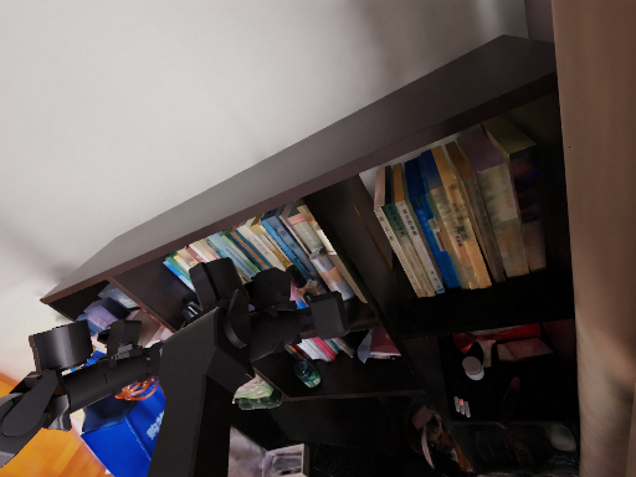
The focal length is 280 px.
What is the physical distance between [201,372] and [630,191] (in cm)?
31.4

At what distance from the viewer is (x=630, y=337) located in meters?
0.24

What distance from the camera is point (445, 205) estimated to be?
1.263ft

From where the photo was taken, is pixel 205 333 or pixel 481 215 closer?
pixel 205 333

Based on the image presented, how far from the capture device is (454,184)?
363 millimetres

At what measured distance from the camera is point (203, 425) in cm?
19.0

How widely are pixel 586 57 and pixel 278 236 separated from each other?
43.3 cm

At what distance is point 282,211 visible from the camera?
19.42 inches

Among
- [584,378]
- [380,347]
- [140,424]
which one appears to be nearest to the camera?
[584,378]

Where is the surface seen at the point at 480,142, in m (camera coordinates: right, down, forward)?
(0.239, -0.142, 0.413)

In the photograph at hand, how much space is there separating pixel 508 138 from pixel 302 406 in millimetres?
907

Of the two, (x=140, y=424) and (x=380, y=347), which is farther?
(x=140, y=424)

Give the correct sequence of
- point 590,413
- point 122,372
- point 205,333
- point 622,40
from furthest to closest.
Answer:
point 122,372 → point 590,413 → point 205,333 → point 622,40

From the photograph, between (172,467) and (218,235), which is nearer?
(172,467)

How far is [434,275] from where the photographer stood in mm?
471

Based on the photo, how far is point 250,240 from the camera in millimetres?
525

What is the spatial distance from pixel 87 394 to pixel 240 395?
0.39m

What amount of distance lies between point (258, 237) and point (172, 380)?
0.32 m

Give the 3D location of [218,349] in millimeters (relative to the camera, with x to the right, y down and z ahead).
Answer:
(-84, 93, 235)

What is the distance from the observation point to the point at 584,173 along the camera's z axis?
185mm

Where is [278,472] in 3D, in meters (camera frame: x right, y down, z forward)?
(-0.140, 0.840, 1.006)

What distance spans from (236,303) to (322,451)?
1.01m

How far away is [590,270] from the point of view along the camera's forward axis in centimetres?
22.6
